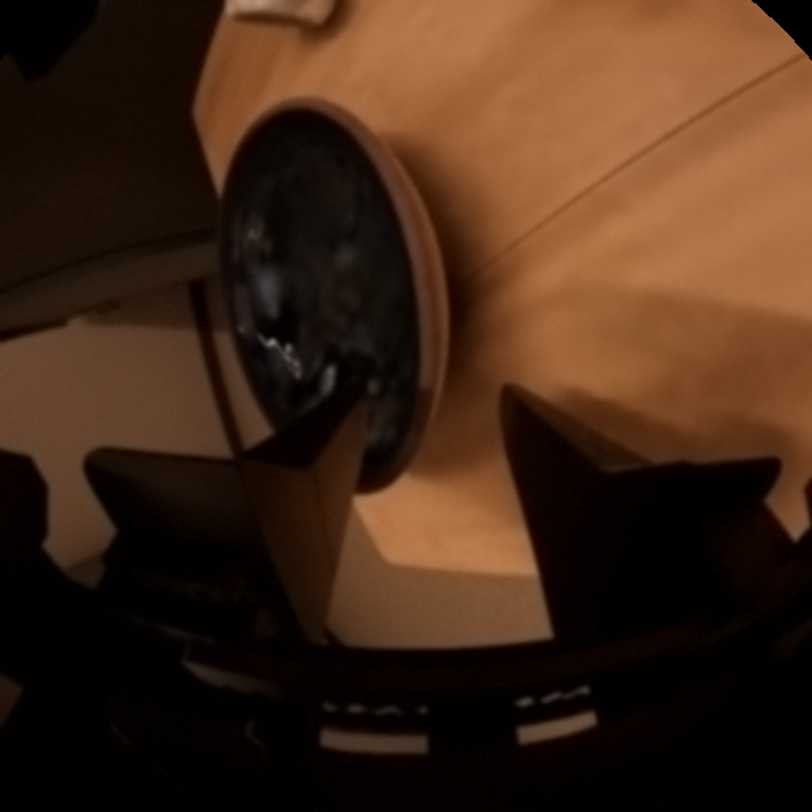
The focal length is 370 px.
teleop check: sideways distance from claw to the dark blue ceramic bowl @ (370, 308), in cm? left: 2.8 centimetres
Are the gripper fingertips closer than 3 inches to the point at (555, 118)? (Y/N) N
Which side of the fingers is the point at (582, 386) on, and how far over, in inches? right: 2.3 inches
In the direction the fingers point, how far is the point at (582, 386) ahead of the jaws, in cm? 1.5 centimetres
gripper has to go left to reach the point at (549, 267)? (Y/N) N
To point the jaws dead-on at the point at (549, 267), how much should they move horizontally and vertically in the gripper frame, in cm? right: 4.3 centimetres, up: 3.7 centimetres
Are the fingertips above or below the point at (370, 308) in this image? below
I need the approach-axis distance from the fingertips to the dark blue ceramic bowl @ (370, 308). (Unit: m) 0.091 metres
